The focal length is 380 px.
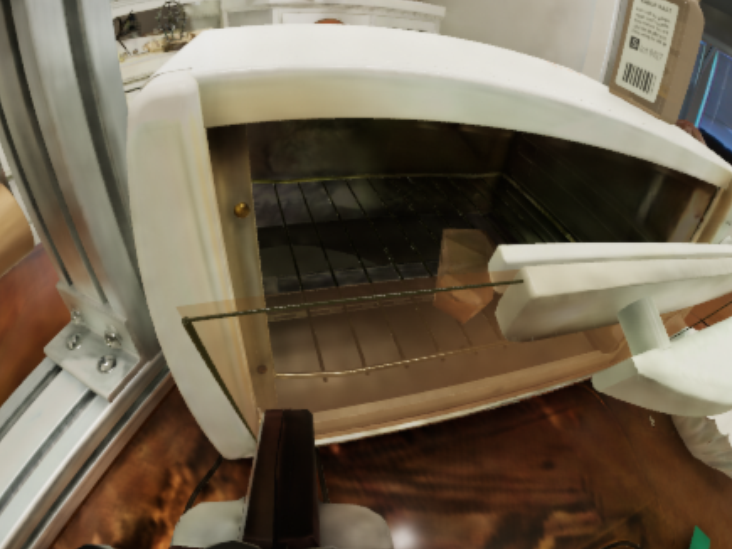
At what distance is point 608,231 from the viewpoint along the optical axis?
0.256 m

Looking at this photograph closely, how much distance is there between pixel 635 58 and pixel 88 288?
35.3 centimetres

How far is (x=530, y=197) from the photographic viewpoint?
33.5 centimetres

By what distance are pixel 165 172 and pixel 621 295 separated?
92 mm

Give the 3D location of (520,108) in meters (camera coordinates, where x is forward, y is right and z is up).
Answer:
(0.097, 0.046, 0.049)

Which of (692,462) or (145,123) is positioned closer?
(145,123)

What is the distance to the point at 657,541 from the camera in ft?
0.549

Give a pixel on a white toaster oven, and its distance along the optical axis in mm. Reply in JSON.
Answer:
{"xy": [302, 175], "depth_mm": 318}

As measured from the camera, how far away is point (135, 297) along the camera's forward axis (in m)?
0.170

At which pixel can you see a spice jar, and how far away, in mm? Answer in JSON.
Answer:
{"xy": [638, 64], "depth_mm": 167}

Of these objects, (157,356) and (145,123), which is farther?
(157,356)

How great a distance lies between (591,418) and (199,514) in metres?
0.295

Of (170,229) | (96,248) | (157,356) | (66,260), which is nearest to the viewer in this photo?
(170,229)

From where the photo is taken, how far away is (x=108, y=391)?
16.6cm

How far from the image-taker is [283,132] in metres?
0.300

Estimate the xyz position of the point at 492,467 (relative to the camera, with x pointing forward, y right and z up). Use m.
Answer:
(0.211, 0.086, -0.119)

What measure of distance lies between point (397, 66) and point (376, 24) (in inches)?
76.09

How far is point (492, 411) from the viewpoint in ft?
0.797

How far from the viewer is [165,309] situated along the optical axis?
95 mm
